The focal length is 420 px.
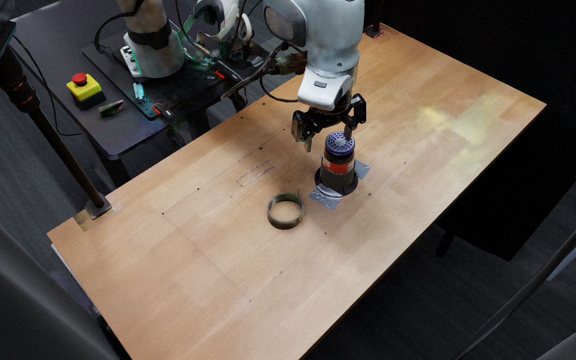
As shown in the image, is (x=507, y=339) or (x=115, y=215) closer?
(x=115, y=215)

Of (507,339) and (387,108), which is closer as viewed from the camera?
(387,108)

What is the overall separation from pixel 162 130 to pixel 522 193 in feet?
4.114

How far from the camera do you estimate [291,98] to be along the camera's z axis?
1222 millimetres

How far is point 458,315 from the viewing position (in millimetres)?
1680

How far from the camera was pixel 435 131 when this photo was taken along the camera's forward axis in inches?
44.22

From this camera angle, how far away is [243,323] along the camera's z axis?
2.689ft

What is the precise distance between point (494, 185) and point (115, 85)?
136.4 cm

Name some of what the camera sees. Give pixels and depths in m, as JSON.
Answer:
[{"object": "white curved gadget", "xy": [223, 10], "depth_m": 1.196}, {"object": "cylindrical food container", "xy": [329, 160], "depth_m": 0.938}]

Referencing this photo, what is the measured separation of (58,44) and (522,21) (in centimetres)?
146.8

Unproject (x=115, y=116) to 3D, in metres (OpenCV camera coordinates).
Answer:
(-0.500, -0.184, 1.223)

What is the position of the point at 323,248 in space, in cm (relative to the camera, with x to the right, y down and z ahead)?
(7.8, 15.0, 91.5)

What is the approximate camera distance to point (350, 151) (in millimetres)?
916

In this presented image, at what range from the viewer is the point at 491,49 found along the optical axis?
125.6 centimetres

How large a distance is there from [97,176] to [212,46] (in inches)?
44.97

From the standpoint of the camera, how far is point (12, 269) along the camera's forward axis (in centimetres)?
55.4

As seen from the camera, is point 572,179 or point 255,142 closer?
point 255,142

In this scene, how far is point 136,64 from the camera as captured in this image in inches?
50.45
